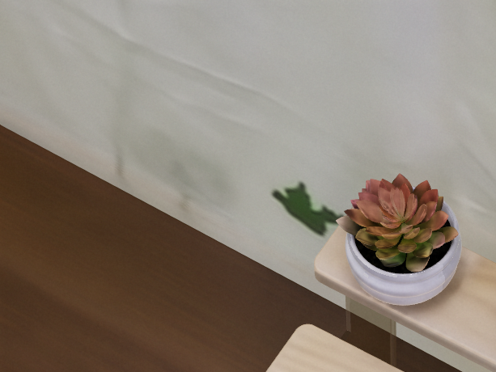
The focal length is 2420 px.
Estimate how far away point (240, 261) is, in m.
1.525
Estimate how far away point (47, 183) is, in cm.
156.1
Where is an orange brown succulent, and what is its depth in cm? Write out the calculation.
Location: (389, 229)
Opposite edges: (384, 179), (420, 303)
Size in the image = √((420 - 384)² + (303 - 179)²) = 129 px
Physical size ≈ 6.8 cm
Depth = focal length · physical size / size in the image = 2420 · 6.8 / 129 = 127.6 cm
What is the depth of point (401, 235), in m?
1.259
